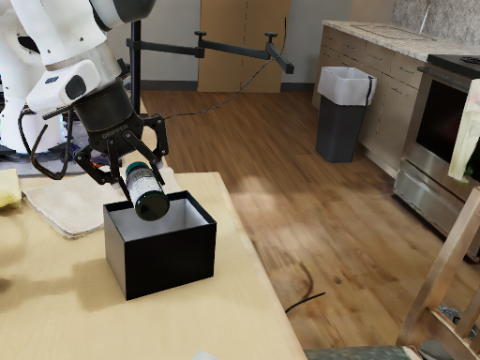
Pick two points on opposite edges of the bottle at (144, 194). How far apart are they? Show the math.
Real span ≈ 4.9 cm
Opposite edges: (132, 201), (162, 186)
Span in pixels = √((162 - 132)² + (201 - 186)²) = 34 px
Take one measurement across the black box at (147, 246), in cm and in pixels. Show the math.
Real span ≈ 19.2 cm
Opposite edges: (106, 254), (216, 235)
Span in pixels = √((216 - 106)² + (254 - 235)²) = 112 px
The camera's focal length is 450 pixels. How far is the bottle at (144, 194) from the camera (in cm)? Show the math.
Depth = focal length · real span / span in pixels = 450 · 4.9 / 34 = 64.9 cm
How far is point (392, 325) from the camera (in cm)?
179.8
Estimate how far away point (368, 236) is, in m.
2.383
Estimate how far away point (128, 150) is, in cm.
65.9
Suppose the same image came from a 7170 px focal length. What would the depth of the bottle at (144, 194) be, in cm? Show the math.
Depth = focal length · real span / span in pixels = 7170 · 4.9 / 34 = 1033.3 cm
